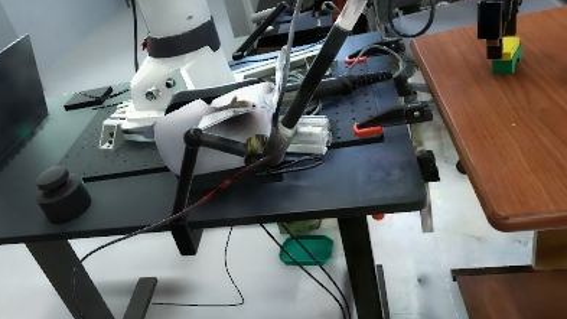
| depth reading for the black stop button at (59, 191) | 70.8 cm |
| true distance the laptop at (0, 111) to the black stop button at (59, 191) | 37.6 cm |
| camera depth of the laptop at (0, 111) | 93.3 cm |
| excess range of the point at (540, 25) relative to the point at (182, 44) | 24.6 cm |
